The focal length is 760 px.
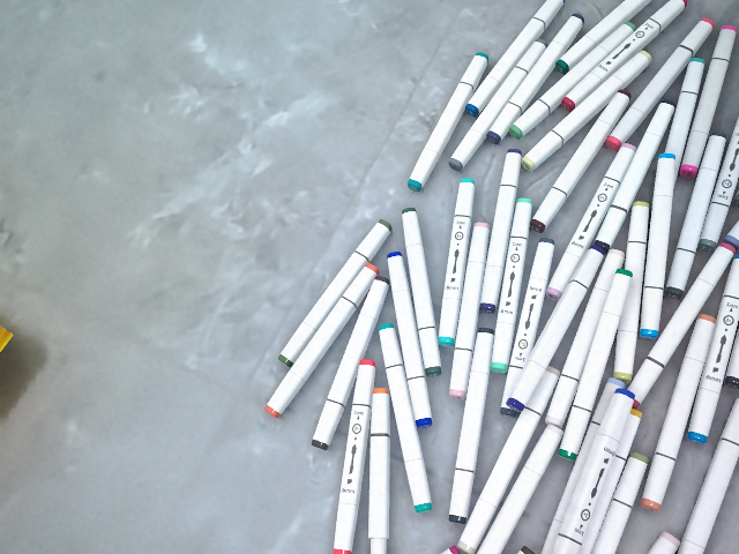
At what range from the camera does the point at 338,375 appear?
0.619m

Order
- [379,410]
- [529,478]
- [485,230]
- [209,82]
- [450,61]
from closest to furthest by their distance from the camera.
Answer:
[529,478], [379,410], [485,230], [450,61], [209,82]

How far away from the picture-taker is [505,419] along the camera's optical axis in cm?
59.1

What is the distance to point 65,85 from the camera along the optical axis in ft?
2.731

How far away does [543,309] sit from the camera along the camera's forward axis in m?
0.620

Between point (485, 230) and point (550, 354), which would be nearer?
point (550, 354)

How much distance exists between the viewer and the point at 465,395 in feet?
1.962

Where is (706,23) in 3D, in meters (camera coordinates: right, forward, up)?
(0.300, 0.677, 0.226)

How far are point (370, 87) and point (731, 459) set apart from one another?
45.7 centimetres

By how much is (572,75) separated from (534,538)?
15.74 inches

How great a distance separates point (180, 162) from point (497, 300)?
35.0cm

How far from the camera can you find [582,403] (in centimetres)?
56.6

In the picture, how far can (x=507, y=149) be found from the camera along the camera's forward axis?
685mm

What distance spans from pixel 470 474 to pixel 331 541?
119 millimetres

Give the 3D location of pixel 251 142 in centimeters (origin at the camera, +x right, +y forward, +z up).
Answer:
(-11.7, 74.9, 13.3)

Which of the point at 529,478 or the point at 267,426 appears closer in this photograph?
the point at 529,478

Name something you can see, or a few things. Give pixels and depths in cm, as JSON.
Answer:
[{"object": "white marker", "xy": [560, 282], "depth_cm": 61.1}]

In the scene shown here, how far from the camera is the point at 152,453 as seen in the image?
25.28 inches
